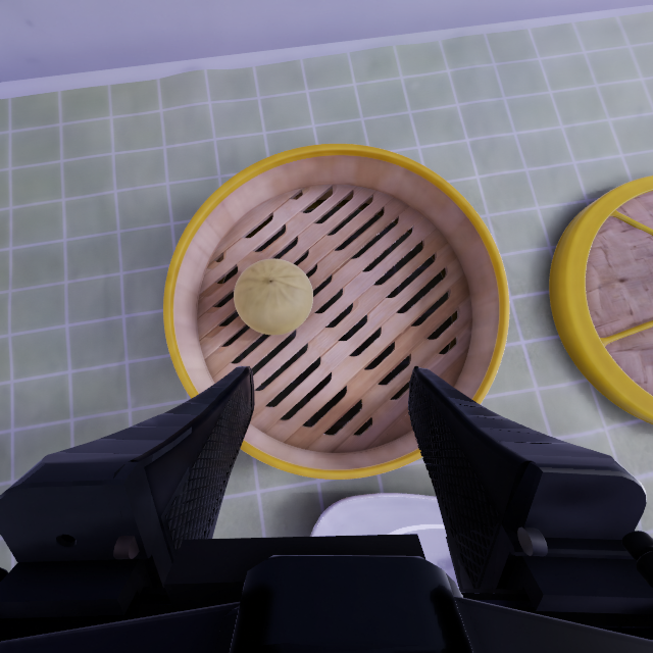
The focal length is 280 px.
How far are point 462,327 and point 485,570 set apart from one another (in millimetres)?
171

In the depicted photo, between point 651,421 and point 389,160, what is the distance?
0.953 feet

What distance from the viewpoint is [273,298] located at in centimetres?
17.3

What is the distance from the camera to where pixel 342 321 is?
0.684 ft

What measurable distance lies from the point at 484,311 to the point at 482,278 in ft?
0.078

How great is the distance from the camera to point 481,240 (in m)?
0.186

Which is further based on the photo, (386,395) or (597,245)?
(597,245)

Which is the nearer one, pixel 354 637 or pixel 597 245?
pixel 354 637

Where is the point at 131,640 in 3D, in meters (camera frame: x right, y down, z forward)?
(-0.023, 0.037, 0.032)

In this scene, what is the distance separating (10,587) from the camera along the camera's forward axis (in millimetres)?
48

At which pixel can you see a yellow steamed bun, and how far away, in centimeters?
(260,306), 17.2 centimeters

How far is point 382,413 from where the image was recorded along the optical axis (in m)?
0.199

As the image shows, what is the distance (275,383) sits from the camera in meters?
0.202

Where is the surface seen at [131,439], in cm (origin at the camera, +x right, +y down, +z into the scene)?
(-4.3, 2.5, 6.0)

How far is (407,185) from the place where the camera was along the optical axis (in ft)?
0.669

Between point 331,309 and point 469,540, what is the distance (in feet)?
0.523

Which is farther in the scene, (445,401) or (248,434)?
(248,434)

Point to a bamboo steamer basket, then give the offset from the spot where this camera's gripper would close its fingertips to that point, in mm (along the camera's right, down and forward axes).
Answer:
(196,281), offset (-98, -59, 83)

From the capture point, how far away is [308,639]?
0.021m
